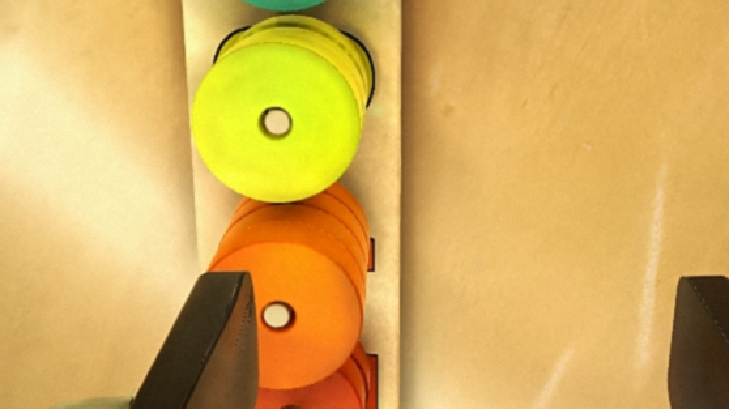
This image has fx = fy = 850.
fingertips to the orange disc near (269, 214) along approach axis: 6.3 cm
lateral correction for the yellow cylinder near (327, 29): Left
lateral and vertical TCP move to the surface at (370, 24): Left by 1.8 cm / up by 2.5 cm
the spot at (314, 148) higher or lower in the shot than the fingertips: Higher
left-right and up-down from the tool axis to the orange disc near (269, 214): Left by 4.0 cm / down by 1.3 cm
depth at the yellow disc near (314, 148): 18.6 cm
